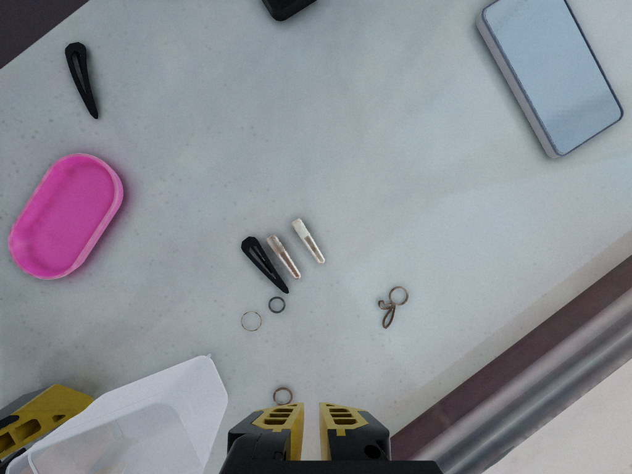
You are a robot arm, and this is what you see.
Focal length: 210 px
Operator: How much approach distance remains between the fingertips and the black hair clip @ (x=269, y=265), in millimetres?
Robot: 49
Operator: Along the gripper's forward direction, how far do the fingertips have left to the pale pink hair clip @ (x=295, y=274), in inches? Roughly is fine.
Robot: 2
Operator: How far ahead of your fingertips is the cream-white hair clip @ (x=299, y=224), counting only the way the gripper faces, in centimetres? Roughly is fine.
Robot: 4
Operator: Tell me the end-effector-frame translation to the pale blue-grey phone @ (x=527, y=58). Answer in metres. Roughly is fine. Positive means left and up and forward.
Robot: [-0.20, 0.29, 0.02]
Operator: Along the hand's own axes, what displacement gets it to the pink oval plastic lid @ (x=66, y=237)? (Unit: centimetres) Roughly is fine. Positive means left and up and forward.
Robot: [23, 12, 4]
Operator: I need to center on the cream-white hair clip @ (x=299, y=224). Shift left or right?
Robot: left
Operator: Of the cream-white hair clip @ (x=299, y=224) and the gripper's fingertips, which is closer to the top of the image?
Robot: the cream-white hair clip @ (x=299, y=224)
